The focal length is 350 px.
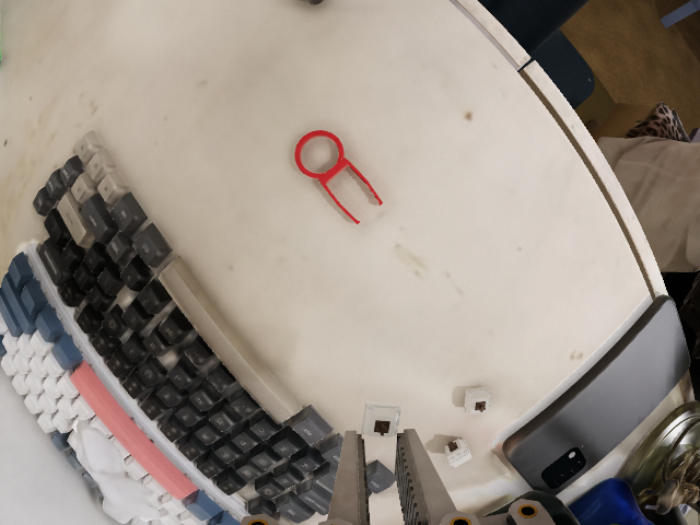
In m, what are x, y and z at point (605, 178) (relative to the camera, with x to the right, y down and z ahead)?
(0.160, -0.053, 0.172)

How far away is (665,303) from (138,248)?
0.345 metres

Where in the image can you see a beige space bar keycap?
(263, 387)

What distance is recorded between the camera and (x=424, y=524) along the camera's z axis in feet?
0.255

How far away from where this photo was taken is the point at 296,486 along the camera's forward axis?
0.680ft

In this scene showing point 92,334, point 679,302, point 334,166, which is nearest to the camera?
point 334,166

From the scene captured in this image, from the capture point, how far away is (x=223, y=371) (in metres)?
0.188

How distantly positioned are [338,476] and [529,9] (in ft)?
2.335

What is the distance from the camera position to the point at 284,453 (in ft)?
0.638

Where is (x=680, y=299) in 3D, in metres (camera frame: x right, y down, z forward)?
(0.380, 0.042, 0.267)

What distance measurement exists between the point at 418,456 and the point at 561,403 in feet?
0.437

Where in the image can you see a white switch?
(374, 422)

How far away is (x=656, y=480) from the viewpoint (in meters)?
0.179

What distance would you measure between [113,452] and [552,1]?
0.793 metres

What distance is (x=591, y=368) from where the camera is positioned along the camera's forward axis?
0.185 meters

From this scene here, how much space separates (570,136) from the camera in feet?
0.571

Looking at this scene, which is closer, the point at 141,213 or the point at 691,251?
the point at 141,213

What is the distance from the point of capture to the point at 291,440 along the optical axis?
0.194 m

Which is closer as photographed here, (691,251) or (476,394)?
(476,394)

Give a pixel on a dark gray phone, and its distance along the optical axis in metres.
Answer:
(566, 444), 0.183 metres

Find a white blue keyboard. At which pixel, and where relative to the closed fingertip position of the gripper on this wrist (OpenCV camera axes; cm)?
(38,354), offset (-23.9, -1.4, 4.4)
